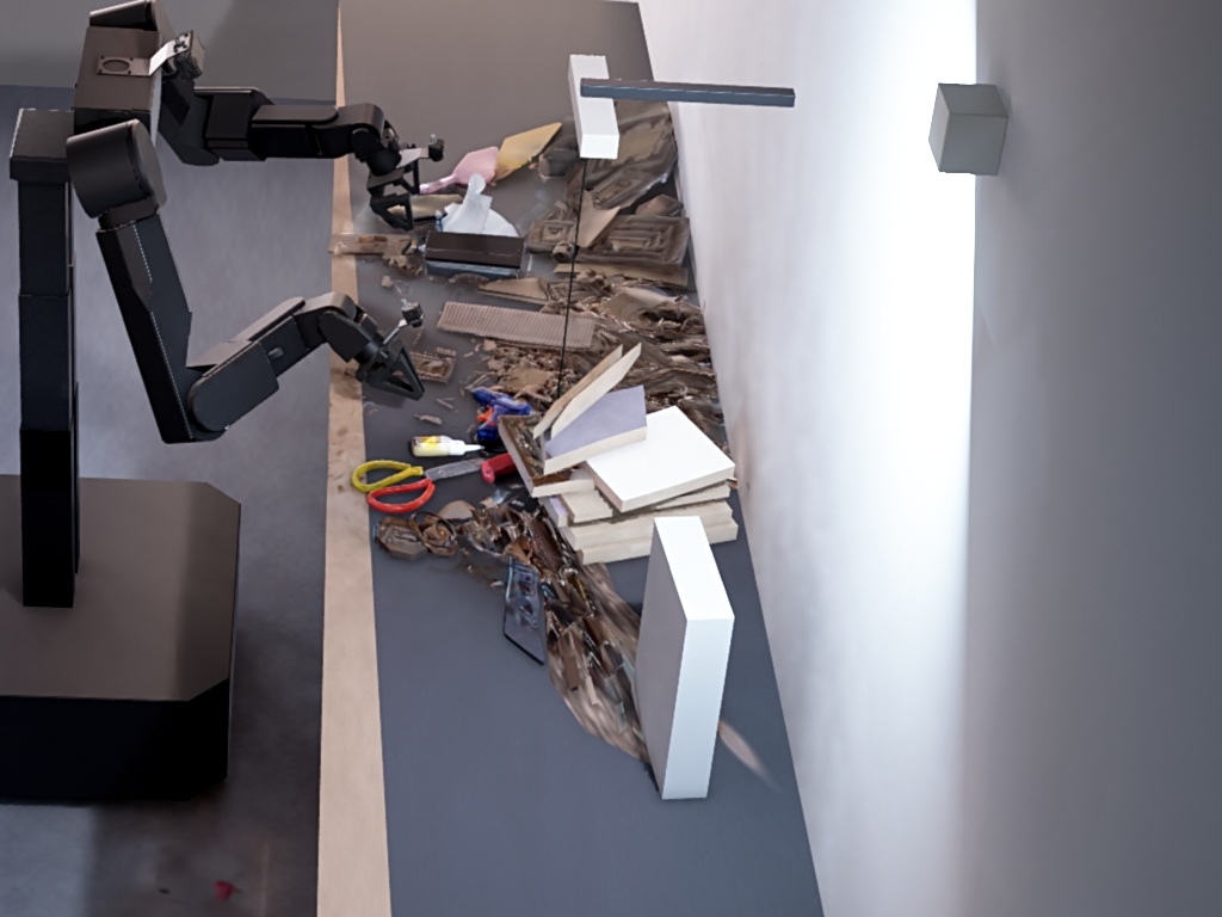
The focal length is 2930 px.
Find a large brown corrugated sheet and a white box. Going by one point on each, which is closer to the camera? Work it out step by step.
Large brown corrugated sheet: pixel (539, 332), depth ≈ 475.1 cm
White box: pixel (689, 707), depth ≈ 378.0 cm
Depths: 378.0 < 475.1
Closer: white box
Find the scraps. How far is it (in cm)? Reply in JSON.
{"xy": [586, 682], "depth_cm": 403.9}
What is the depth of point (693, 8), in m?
5.099
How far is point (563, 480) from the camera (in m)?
4.256
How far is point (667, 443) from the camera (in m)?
4.324
